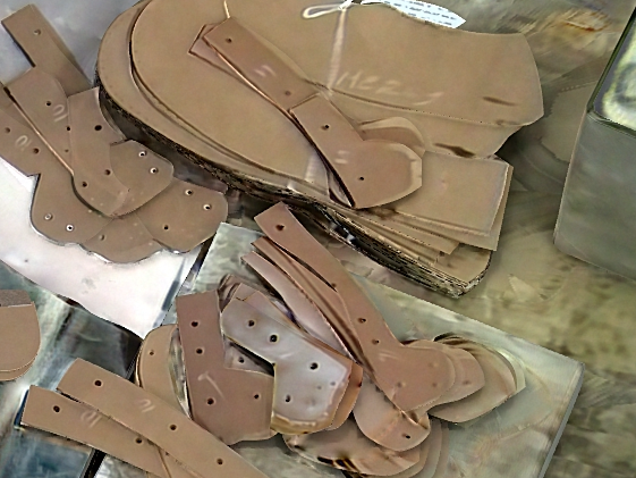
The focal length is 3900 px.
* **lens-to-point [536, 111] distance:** 3.13 m.
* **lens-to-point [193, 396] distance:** 2.99 m.
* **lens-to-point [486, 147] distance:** 3.10 m.
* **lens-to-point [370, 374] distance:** 2.98 m.
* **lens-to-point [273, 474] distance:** 2.97 m.
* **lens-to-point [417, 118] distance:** 3.10 m.
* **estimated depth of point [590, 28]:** 3.23 m.
